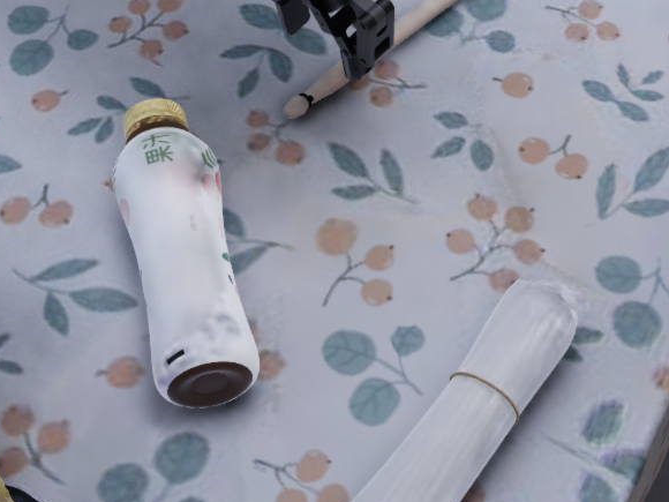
Can I get the width of the white bottle at <203, 290>? 0.057 metres
